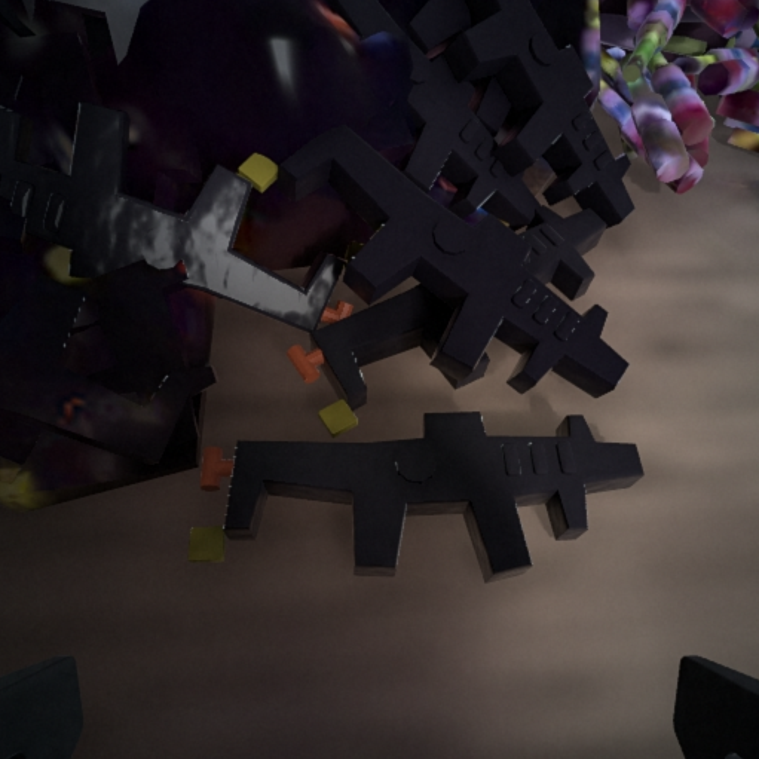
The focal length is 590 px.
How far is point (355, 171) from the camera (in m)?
0.153
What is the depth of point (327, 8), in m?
0.159
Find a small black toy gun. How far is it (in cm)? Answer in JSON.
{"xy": [473, 474], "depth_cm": 14.5}
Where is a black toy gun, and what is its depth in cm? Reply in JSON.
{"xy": [484, 309], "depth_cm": 15.0}
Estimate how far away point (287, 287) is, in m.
0.160
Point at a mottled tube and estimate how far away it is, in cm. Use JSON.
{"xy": [648, 122], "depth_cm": 19.5}
